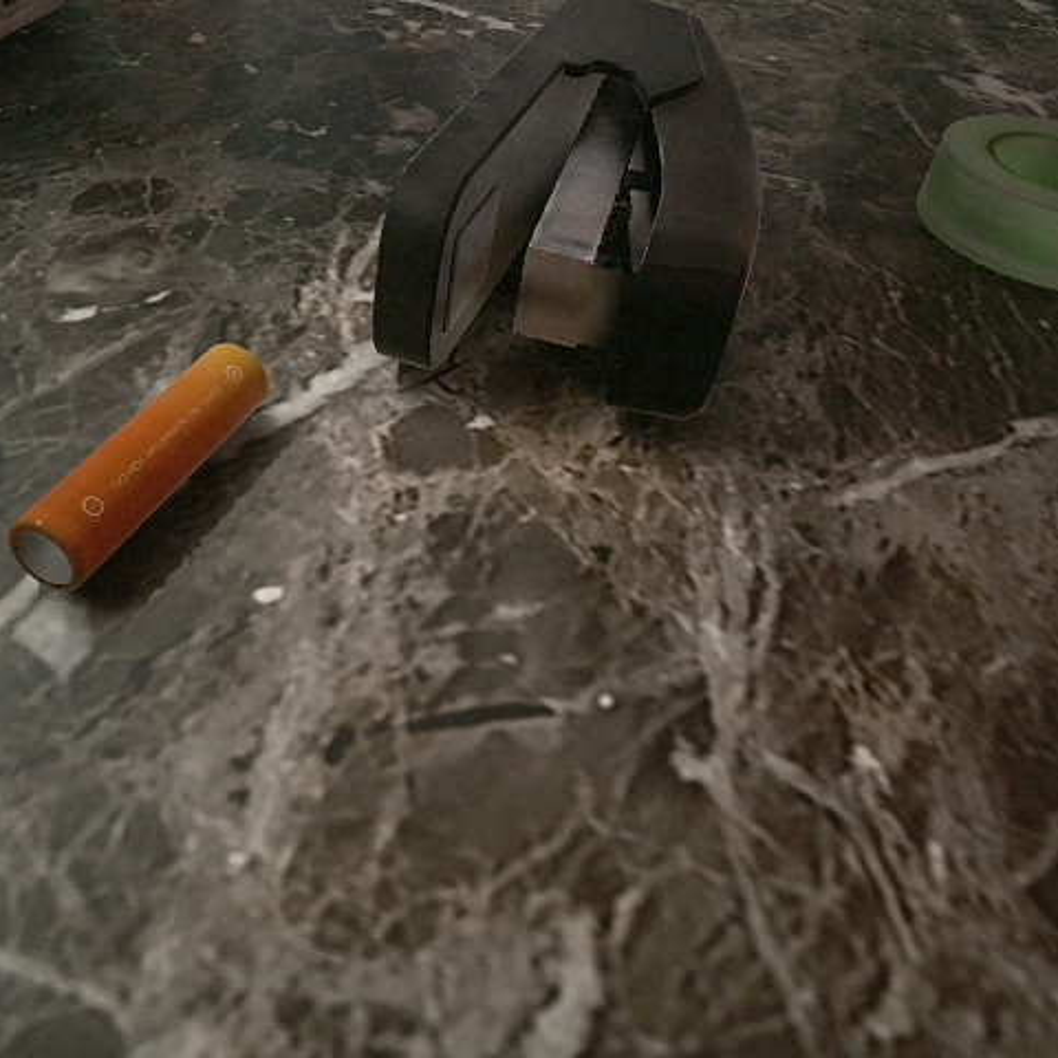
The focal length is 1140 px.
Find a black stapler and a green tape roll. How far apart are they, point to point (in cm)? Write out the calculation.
Black stapler: pixel (677, 210), depth: about 15.6 cm
Green tape roll: pixel (1043, 201), depth: about 20.8 cm
Difference in the image plane: about 7.9 cm
Depth difference = 20.8 - 15.6 = 5.2 cm
Total distance = sqrt(difference in the image plane^2 + depth difference^2) = sqrt(7.9^2 + 5.2^2) = 9.5 cm
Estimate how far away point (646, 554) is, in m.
0.149
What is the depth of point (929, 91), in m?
0.289
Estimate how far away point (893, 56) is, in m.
0.306
